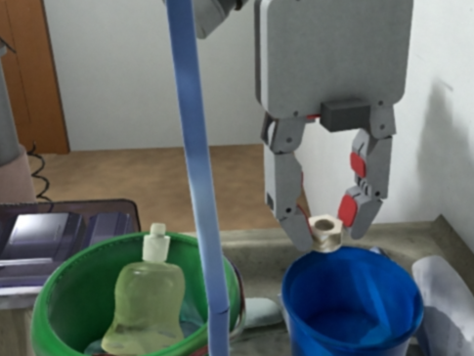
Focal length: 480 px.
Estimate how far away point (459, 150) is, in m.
0.704
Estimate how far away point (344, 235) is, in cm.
76.4
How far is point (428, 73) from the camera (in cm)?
80.5
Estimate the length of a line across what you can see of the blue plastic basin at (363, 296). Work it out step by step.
Physical size ≈ 15.4 cm
Opposite edges: (289, 332), (422, 310)
Size in pixels = sqrt((422 - 289)^2 + (332 - 310)^2) = 135 px
